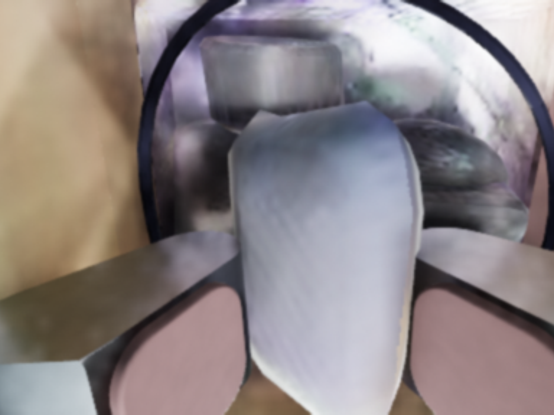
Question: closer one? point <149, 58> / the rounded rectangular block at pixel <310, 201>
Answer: The rounded rectangular block at pixel <310, 201>.

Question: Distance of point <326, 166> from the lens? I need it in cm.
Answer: Approximately 7.4 cm.

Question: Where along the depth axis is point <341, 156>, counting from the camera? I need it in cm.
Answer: Approximately 7.2 cm.

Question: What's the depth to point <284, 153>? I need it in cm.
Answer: Approximately 8.2 cm.

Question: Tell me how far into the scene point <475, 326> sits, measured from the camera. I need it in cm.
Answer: Approximately 7.0 cm.

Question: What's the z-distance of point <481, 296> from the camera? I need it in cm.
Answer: Approximately 7.1 cm.

